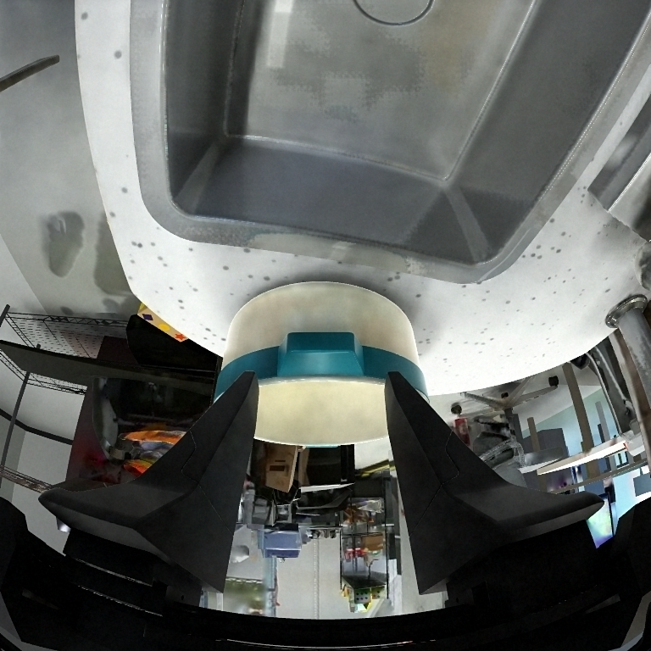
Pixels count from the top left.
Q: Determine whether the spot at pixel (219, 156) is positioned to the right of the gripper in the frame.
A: No
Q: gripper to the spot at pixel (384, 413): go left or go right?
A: Right, judging by the image.
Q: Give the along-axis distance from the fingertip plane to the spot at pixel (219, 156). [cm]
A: The spot at pixel (219, 156) is 9.2 centimeters ahead.
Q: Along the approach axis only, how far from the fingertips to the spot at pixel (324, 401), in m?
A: Around 0.090 meters to go.
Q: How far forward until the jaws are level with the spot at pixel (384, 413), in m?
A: About 0.067 meters, forward only.
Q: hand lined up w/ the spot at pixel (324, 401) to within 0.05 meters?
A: No
